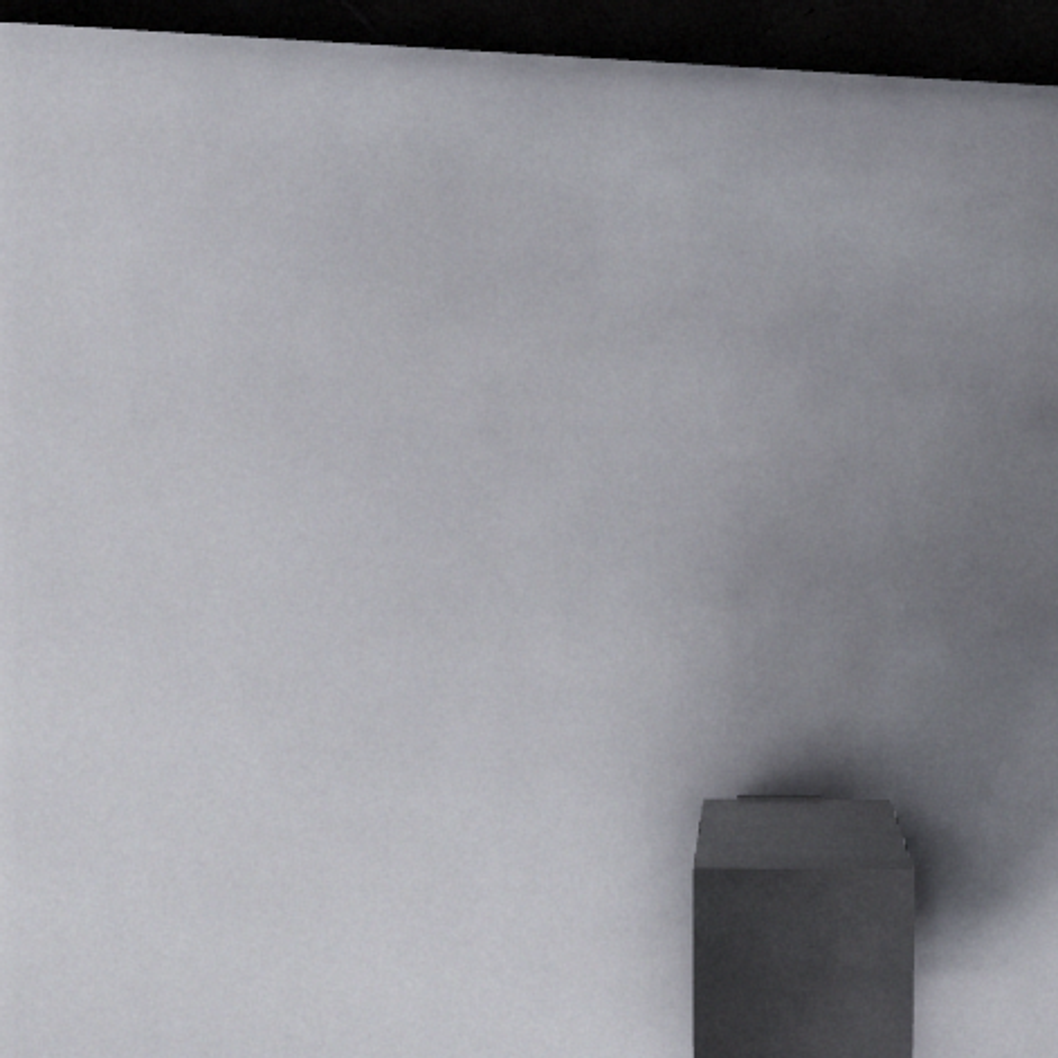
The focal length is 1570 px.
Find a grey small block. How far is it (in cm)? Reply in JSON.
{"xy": [814, 910], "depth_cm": 8.7}
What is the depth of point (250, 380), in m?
0.112
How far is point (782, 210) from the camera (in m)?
0.110
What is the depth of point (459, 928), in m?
0.115
